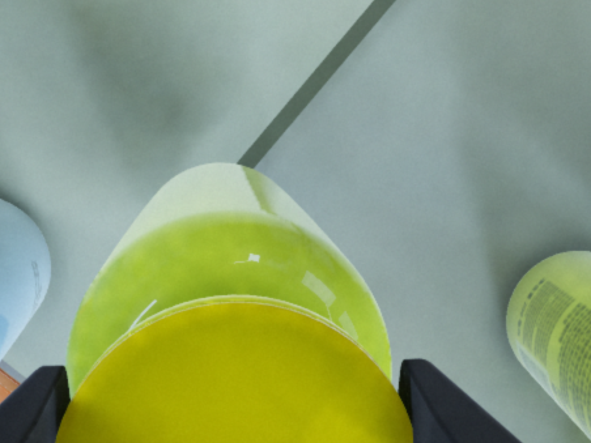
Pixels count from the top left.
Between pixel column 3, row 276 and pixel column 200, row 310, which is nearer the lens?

pixel column 200, row 310

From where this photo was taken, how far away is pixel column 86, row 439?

10.3 cm

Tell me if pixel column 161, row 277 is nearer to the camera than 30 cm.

yes

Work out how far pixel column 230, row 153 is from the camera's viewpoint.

32.6 cm

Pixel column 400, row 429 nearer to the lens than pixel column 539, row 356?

yes

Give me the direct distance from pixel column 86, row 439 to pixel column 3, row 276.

16.9 cm

